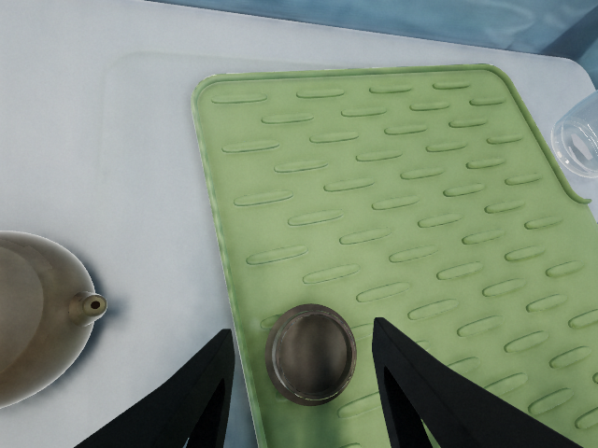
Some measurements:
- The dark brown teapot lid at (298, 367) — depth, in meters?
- Approximately 0.178 m.
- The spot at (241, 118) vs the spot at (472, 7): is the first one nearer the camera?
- yes
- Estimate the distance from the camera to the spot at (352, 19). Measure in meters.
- I'd say 0.298 m.
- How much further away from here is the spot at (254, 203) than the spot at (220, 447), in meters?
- Roughly 0.125 m.
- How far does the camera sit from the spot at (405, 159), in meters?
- Roughly 0.259 m.
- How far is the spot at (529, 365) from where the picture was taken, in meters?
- Around 0.229 m.
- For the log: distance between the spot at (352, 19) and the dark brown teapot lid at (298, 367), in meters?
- Roughly 0.298 m.
